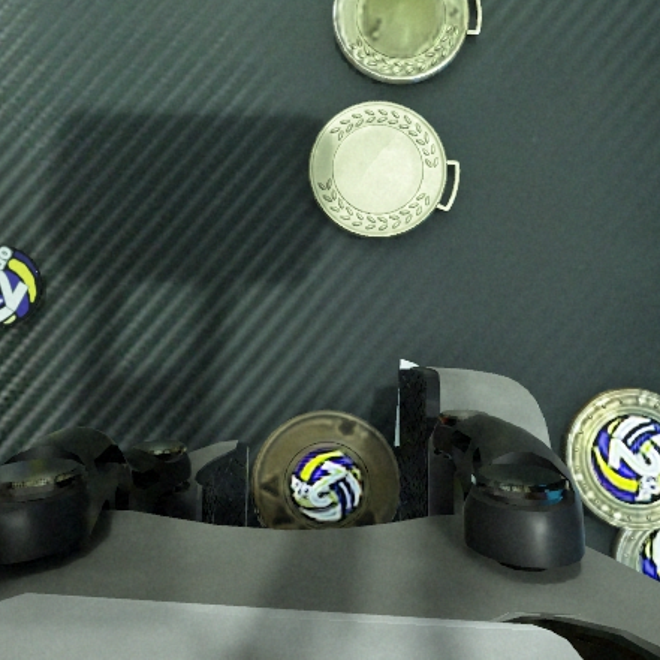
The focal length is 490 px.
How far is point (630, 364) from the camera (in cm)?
13.1
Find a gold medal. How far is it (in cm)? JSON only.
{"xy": [380, 160], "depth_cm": 13.1}
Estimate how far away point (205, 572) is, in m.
0.04
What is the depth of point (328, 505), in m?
0.12
